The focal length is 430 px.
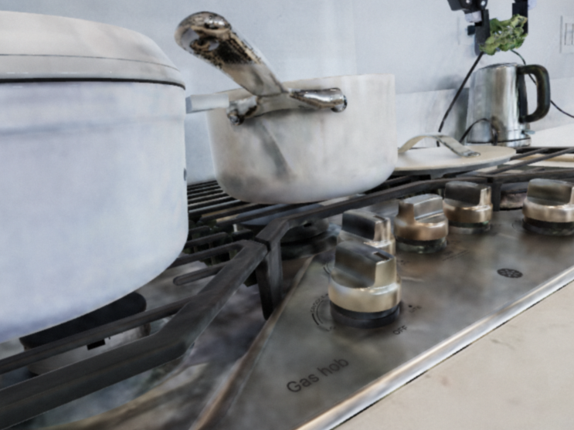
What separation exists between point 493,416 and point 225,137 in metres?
0.305

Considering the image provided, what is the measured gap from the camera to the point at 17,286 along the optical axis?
175mm

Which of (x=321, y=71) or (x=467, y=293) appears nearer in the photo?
(x=467, y=293)

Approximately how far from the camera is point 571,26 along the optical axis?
1388 millimetres

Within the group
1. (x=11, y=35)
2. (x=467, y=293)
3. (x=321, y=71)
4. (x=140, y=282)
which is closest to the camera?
(x=11, y=35)

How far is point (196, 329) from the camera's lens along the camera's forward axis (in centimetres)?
18.8

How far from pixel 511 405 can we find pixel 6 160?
0.741 feet

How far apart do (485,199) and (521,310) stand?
0.433 ft

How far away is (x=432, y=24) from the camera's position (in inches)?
40.97

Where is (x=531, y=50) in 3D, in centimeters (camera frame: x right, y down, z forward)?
(73.6, -49.4, 129.7)

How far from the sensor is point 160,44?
2.188ft

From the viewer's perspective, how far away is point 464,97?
1103 mm

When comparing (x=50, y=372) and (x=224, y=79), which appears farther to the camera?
(x=224, y=79)

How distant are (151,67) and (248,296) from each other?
8.62 inches

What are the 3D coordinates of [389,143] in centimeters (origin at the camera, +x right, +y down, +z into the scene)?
(9.8, -6.8, 41.1)

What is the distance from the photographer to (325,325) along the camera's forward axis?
0.248 meters

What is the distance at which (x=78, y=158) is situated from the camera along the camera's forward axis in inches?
7.13
